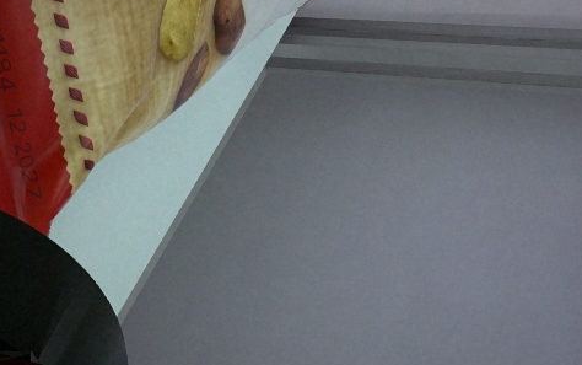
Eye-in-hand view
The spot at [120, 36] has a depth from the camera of 23.1 cm.
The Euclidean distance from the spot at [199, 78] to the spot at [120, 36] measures 5.5 cm.
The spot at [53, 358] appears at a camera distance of 1.8 cm.
